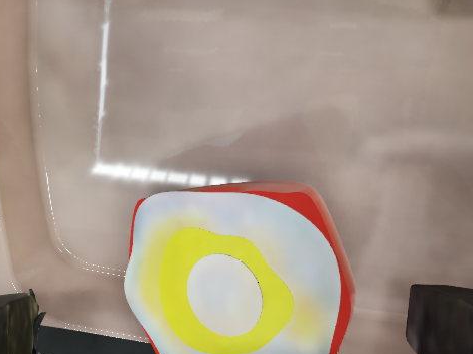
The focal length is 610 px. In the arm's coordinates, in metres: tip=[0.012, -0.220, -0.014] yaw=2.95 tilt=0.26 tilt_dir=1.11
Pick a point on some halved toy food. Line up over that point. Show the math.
Halved toy food: pixel (251, 252)
Spot straight below the gripper: (228, 294)
Error right in the picture ≈ 0.004 m
Error up in the picture ≈ 0.010 m
Picture right, in the arm's axes = (cos(yaw), sin(yaw)) = (cos(2.95), sin(2.95)) = (-0.982, 0.190)
Picture up, in the arm's axes = (-sin(yaw), cos(yaw)) = (-0.190, -0.982)
Move = error right * picture right + error up * picture up = 0.004 * (-0.982, 0.190) + 0.010 * (-0.190, -0.982) = (-0.006, -0.009) m
New position = tip + move = (0.012, -0.220) + (-0.006, -0.009) = (0.006, -0.229) m
Length of the move = sqrt((-0.006)^2 + (-0.009)^2) = 0.011 m
Lined up before moving (within 0.02 m)? 0.011 < 0.02, so yes
